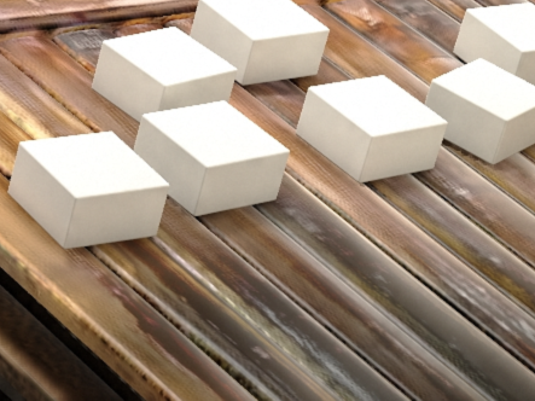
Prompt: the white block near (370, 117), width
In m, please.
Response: ~0.07 m

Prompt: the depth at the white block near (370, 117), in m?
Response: ~1.27 m

